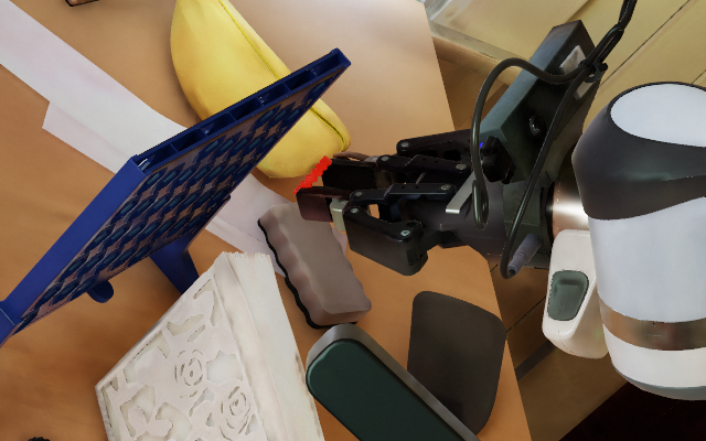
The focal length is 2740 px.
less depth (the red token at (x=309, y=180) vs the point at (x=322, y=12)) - The red token at (x=309, y=180)
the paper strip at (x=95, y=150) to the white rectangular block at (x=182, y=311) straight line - 0.26 m
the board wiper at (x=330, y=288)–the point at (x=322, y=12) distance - 0.35 m
